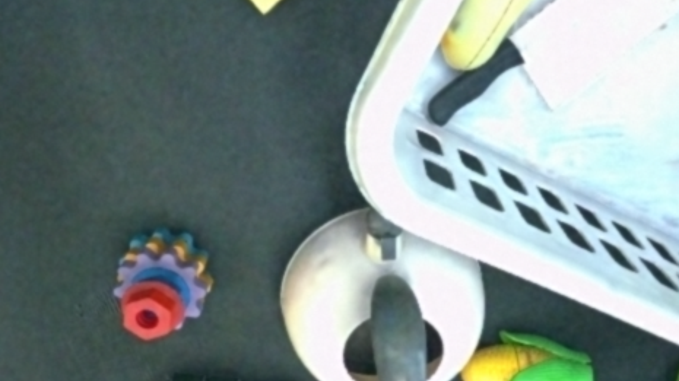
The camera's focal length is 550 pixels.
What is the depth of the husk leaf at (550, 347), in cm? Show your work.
True size ≈ 5.9 cm
Opposite edges: (499, 333), (589, 358)
Size in the image = √((589 - 499)² + (358 - 333)²) = 93 px
Distance = focal length × true size / size in the image = 550 × 5.9 / 93 = 34.9 cm
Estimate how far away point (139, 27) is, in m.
0.29
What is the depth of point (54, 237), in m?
0.34
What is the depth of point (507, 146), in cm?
31.6
